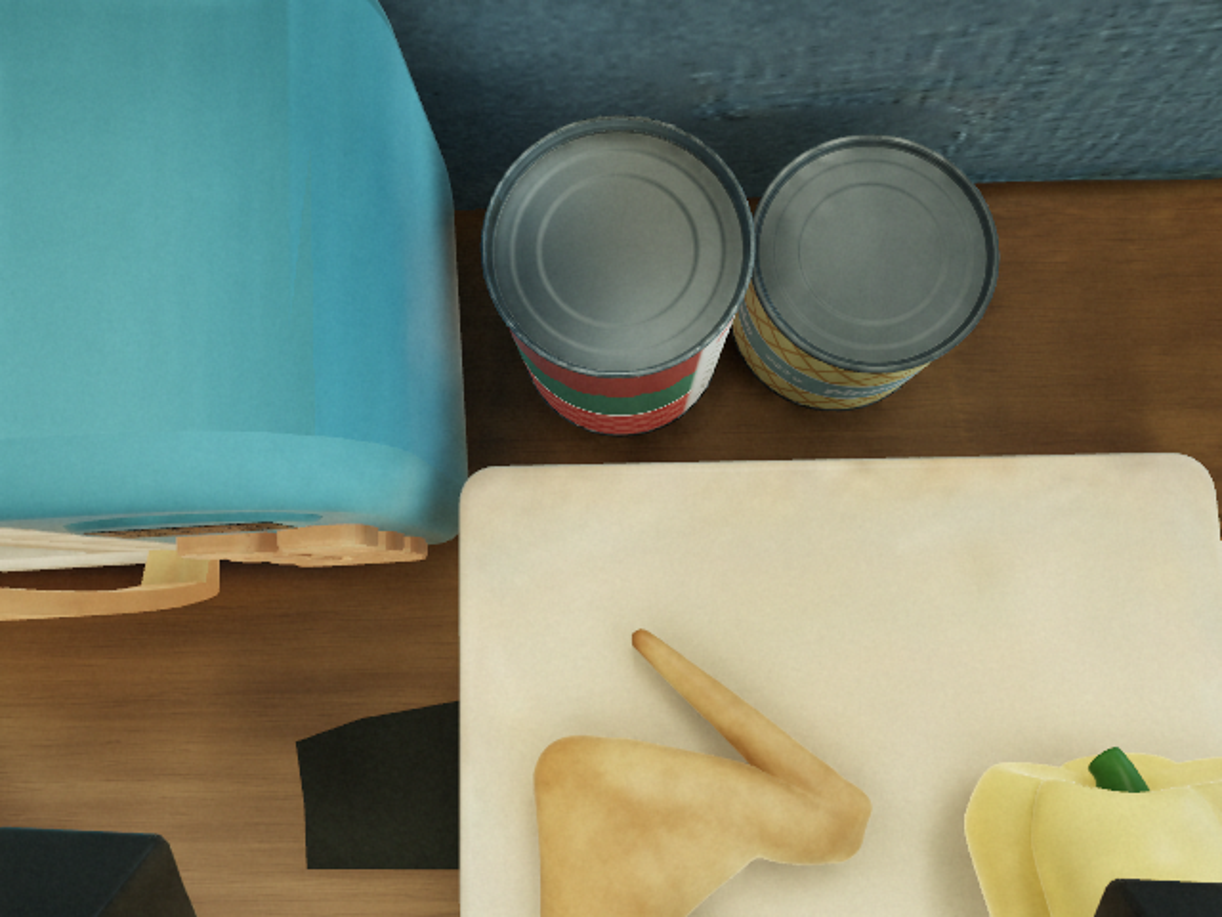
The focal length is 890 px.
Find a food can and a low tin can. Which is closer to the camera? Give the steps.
Food can: pixel (640, 199), depth ≈ 21.0 cm
Low tin can: pixel (863, 298), depth ≈ 23.1 cm
Comparison: 21.0 < 23.1
Answer: food can
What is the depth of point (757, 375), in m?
0.279
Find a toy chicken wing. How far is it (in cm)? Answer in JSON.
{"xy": [692, 805], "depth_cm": 14.9}
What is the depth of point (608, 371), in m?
0.204
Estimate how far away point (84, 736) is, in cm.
27.2
